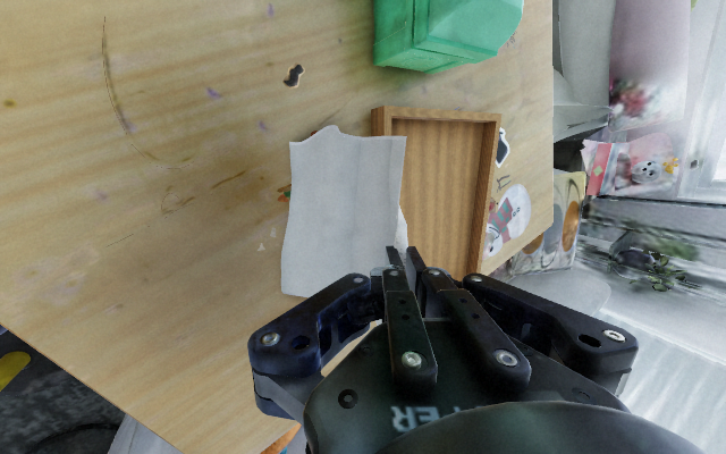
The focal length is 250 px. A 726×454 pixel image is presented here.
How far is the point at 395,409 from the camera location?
0.199 ft

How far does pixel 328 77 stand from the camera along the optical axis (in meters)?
0.218

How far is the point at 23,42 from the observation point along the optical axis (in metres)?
0.141

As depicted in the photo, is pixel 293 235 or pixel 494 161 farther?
pixel 494 161

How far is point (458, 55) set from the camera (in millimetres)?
199

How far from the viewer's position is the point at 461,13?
0.157m

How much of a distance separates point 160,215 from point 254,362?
17.2 cm

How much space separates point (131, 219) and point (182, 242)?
35 mm

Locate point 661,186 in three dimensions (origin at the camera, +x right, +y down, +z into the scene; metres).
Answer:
(1.483, -0.200, 1.238)

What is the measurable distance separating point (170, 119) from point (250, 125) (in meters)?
0.052

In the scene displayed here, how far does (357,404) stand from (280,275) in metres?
0.200

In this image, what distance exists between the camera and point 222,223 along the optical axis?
210mm

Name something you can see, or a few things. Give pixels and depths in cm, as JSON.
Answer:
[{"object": "wooden tray wall", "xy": [429, 116], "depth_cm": 24.6}, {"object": "flowered pillow", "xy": [653, 59], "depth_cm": 89.9}]

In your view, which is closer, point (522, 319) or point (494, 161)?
point (522, 319)

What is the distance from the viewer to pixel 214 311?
226 millimetres

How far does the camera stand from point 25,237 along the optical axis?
16.1cm

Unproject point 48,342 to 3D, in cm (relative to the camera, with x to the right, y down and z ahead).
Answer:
(-22.6, 8.3, 17.9)
